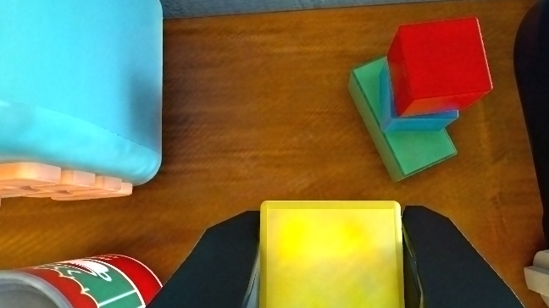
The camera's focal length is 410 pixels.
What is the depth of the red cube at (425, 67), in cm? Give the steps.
Physical span ≈ 3.8 cm
Opposite edges: (389, 72), (486, 60)
Span in pixels = √((486 - 389)² + (72 - 60)²) = 98 px
Depth = focal length × physical span / span in pixels = 410 × 3.8 / 98 = 15.9 cm
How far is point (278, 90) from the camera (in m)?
0.24
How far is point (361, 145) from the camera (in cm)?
23.4
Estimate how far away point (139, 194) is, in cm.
22.9
